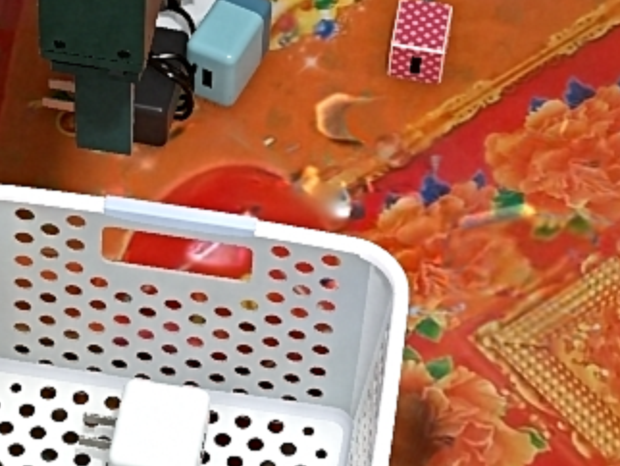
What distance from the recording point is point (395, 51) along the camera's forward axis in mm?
1598

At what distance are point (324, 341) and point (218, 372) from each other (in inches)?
2.24

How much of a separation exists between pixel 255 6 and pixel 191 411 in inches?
9.89

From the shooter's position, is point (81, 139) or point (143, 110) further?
point (143, 110)

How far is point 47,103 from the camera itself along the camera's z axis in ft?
5.160

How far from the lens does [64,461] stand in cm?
144.5

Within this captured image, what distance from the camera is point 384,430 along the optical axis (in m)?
1.328

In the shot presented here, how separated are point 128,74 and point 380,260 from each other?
15.4cm

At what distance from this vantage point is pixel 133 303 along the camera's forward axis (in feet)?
4.702

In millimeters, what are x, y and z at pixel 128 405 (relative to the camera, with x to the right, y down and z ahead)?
(-82, 78, 1430)

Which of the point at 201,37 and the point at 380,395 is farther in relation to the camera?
the point at 201,37

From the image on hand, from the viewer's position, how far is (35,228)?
140.7 centimetres

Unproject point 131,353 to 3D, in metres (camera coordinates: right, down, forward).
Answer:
(-0.082, 0.055, 1.457)

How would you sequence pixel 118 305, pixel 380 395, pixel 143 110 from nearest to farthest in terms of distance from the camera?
pixel 380 395
pixel 118 305
pixel 143 110

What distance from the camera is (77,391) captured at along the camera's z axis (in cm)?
146.9

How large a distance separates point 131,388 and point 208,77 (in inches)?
8.26

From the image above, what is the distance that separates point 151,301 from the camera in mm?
1431
